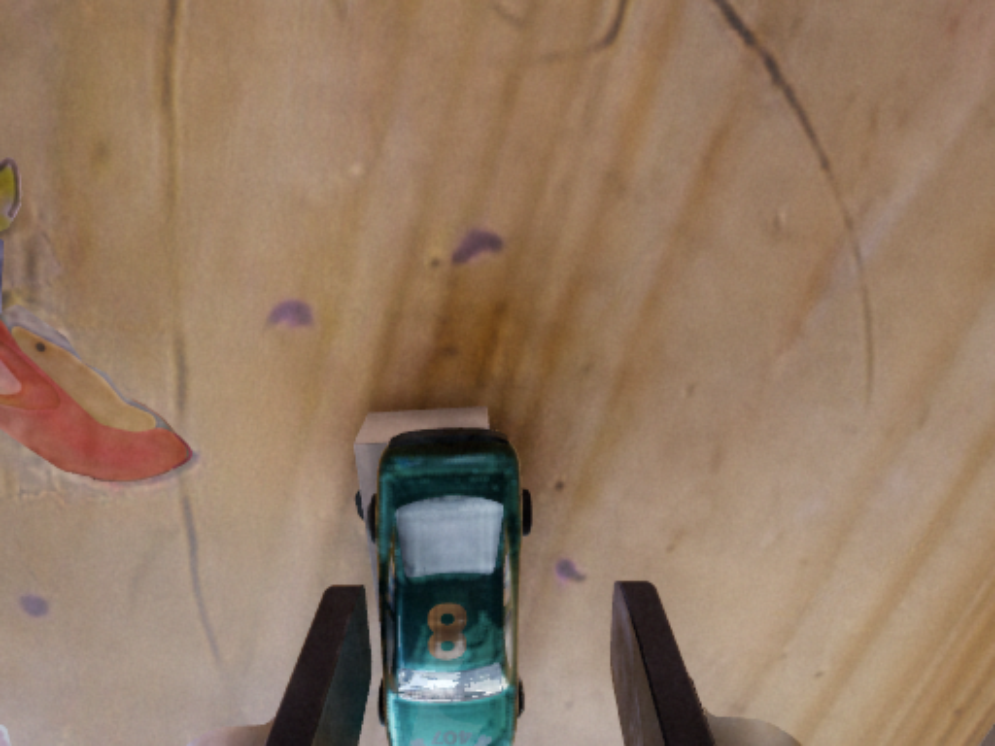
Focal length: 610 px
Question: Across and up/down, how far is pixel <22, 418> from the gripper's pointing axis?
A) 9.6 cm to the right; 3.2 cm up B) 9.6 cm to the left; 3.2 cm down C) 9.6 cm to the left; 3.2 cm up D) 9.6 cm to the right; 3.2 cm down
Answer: C)

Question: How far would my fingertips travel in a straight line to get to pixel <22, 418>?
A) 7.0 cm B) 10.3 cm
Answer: B)

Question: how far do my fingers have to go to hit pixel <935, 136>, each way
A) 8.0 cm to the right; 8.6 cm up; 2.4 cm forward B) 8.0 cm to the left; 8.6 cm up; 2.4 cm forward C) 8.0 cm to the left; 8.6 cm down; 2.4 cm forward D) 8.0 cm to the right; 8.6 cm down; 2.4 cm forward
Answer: A)

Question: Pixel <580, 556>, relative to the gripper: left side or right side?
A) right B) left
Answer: A)

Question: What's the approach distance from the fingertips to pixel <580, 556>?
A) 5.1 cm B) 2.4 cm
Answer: B)

